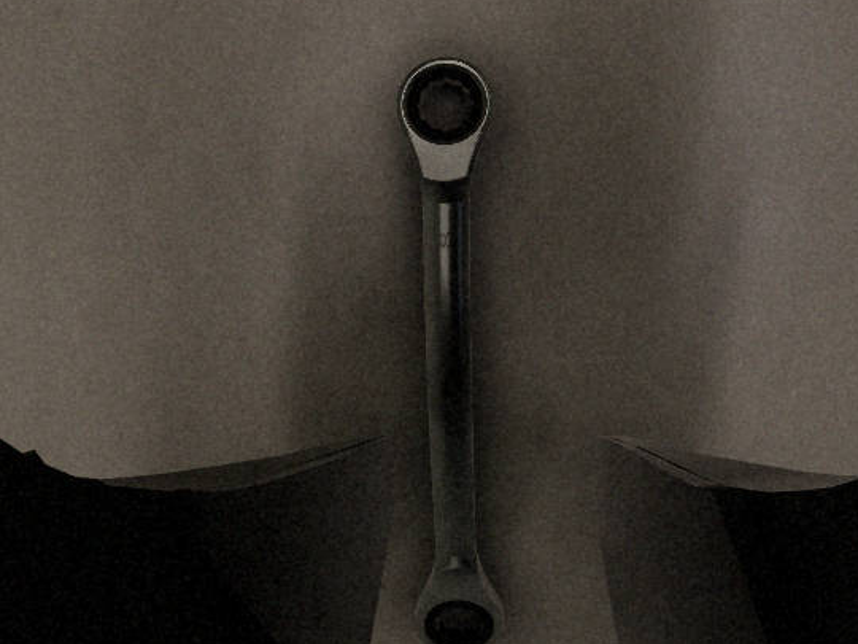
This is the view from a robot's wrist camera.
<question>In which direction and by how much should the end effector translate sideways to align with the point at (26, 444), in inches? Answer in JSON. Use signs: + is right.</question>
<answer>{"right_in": -5.2}</answer>
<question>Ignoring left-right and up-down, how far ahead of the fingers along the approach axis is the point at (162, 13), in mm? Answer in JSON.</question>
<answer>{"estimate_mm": 56}</answer>
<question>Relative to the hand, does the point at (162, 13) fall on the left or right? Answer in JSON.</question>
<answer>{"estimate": "left"}</answer>
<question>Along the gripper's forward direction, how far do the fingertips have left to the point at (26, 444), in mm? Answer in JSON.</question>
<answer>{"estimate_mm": 12}</answer>
